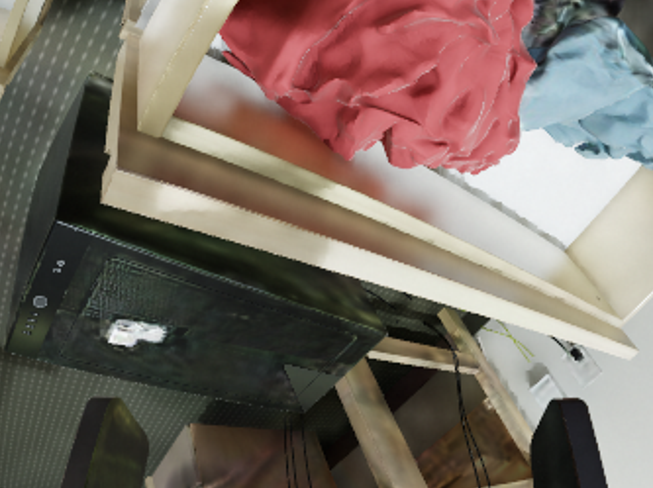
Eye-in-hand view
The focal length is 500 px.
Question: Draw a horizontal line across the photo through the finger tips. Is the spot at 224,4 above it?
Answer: yes

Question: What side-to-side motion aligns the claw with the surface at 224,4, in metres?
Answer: left 0.052 m

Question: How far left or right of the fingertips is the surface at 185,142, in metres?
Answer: left 0.077 m

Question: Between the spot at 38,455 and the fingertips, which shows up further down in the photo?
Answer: the spot at 38,455

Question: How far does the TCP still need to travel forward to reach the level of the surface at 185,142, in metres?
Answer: 0.138 m

